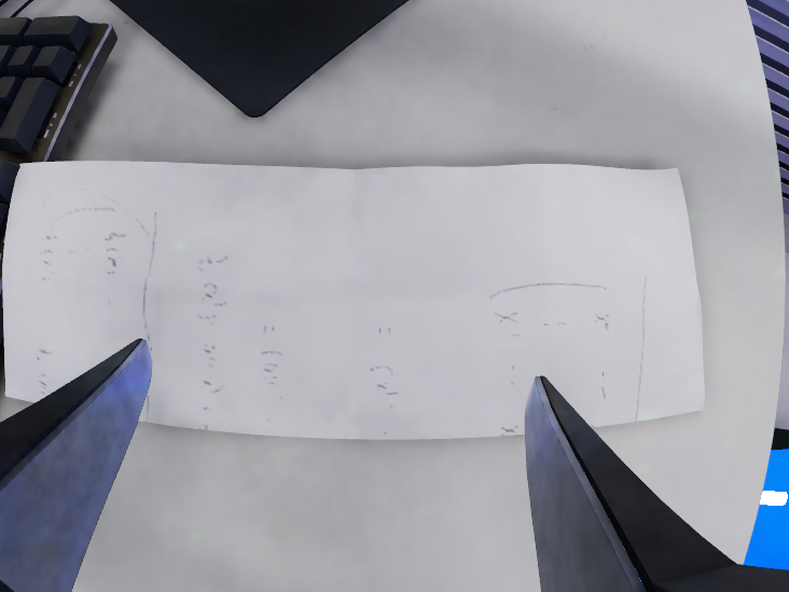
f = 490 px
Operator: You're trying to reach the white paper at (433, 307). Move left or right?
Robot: right
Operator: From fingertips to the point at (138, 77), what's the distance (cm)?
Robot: 20.7
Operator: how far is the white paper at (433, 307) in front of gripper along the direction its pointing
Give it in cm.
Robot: 7.1
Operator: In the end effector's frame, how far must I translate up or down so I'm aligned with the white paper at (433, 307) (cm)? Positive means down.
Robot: 3.2
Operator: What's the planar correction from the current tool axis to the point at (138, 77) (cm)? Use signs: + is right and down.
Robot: [-12.8, -4.0]
